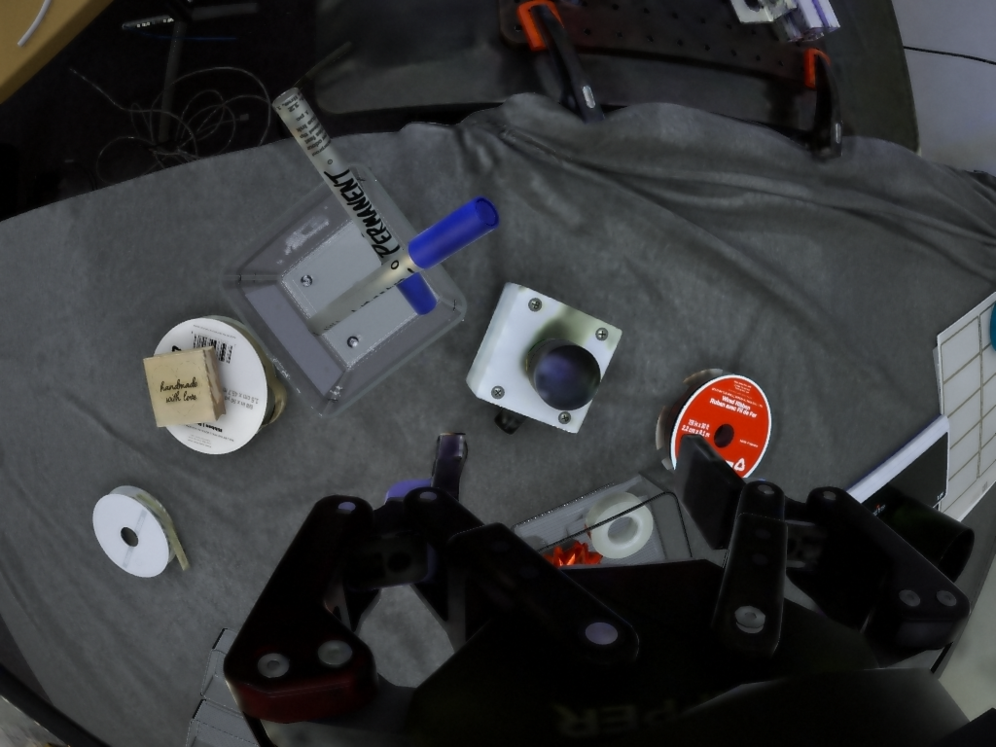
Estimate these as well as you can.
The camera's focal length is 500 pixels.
**Is the arm lined up on the emergency stop box seen at column 567, row 349, give or take 8 mm?**
No

**Is the arm lined up on the permanent marker seen at column 370, row 219, give or take 48 mm?**
No

**Give the along-axis distance from the fingertip plane to the permanent marker seen at column 370, row 219. Give it in mm.**
103

